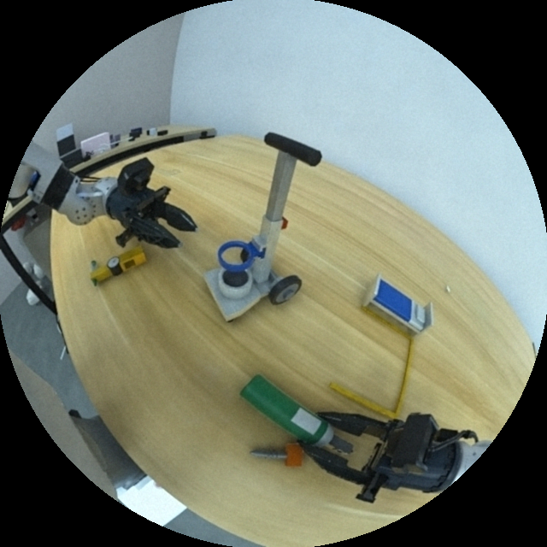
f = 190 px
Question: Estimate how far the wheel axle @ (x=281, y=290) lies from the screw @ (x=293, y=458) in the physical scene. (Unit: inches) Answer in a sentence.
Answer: distance from the screw @ (x=293, y=458) to the wheel axle @ (x=281, y=290) is roughly 7.4 inches

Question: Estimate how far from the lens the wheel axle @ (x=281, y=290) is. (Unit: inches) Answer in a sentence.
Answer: The wheel axle @ (x=281, y=290) appears at a camera distance of 8.6 inches.

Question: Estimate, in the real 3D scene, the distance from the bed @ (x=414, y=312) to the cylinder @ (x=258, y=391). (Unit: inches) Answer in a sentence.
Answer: Between the bed @ (x=414, y=312) and the cylinder @ (x=258, y=391), the distance is 10.4 inches.

